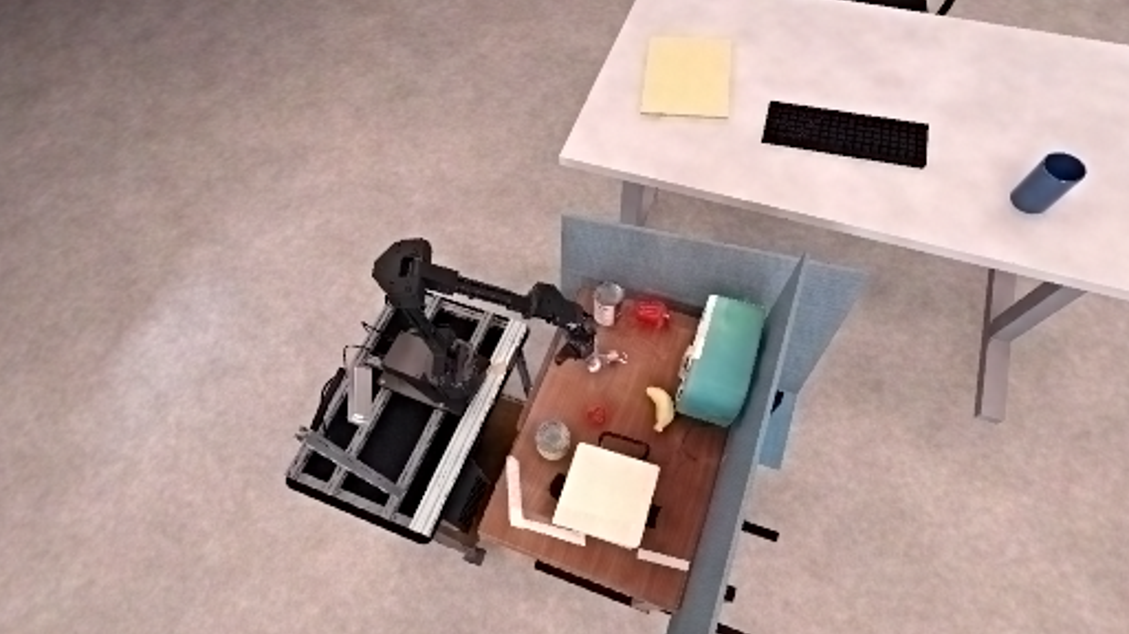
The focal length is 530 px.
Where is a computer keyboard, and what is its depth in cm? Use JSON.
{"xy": [815, 130], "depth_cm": 122.4}
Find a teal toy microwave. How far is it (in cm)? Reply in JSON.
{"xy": [714, 346], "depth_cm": 95.2}
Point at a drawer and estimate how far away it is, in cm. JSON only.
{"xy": [615, 489], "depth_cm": 91.4}
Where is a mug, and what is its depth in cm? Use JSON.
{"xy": [1044, 192], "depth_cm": 107.1}
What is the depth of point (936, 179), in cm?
117.6
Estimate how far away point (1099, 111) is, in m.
1.221
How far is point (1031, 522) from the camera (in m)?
1.567
